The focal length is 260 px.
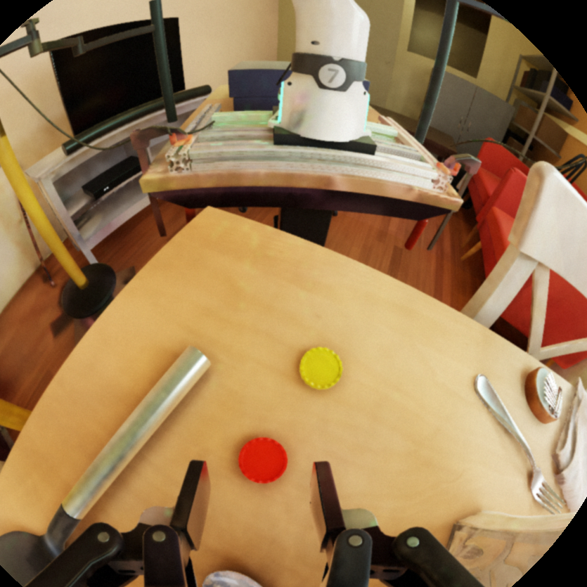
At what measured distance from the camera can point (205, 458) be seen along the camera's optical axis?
139 millimetres

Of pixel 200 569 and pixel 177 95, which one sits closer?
pixel 200 569

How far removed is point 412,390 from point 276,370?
111 mm

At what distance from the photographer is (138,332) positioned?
18.5 cm

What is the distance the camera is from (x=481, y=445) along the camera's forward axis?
0.15m

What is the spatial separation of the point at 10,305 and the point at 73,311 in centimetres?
69.5

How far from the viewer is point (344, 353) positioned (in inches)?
7.71

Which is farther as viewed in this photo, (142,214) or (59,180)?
(142,214)

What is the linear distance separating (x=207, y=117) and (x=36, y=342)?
1330 millimetres

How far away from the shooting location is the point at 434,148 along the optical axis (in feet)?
4.67

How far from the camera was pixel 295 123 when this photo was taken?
13.65 inches

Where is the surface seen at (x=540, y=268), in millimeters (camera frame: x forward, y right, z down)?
(204, 294, -34)

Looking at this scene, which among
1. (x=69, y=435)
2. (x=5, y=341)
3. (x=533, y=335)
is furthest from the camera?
(x=5, y=341)

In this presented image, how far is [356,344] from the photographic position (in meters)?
0.20

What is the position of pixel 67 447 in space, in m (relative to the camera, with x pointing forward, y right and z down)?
(0.117, -0.173, 0.120)

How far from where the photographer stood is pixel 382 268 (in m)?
1.30

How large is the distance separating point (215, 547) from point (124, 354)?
6.39 inches

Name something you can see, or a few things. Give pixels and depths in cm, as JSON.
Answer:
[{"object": "yellow token", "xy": [319, 363], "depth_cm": 18.4}, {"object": "chair", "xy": [538, 217], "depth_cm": 15.9}, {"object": "silver fork", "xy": [481, 386], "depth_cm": 18.5}, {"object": "small brown thumb piano", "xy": [539, 378], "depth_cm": 17.6}]
